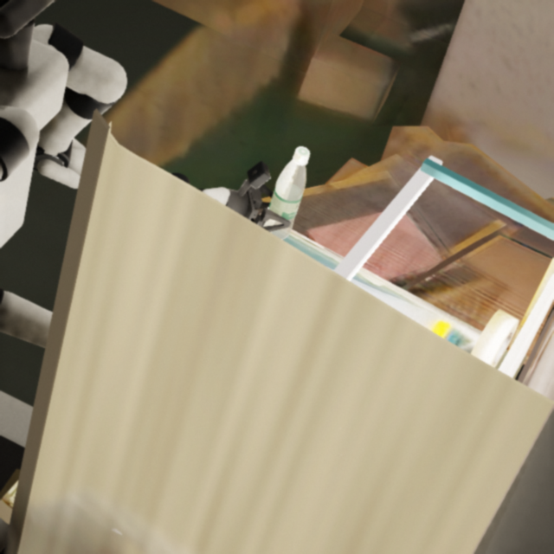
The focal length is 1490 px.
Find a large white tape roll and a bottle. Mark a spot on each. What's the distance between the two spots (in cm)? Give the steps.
Large white tape roll: pixel (505, 326), depth ≈ 295.7 cm
Bottle: pixel (287, 188), depth ≈ 305.1 cm
Offset in the image plane ≈ 51.7 cm
Depth offset = 305.1 - 295.7 = 9.4 cm
Distance = sqrt(offset in the image plane^2 + depth offset^2) = sqrt(51.7^2 + 9.4^2) = 52.5 cm
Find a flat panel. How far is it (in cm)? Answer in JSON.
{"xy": [451, 222], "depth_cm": 373.7}
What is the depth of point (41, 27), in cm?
263.8
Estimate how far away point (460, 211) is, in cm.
378.1
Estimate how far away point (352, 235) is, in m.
3.591
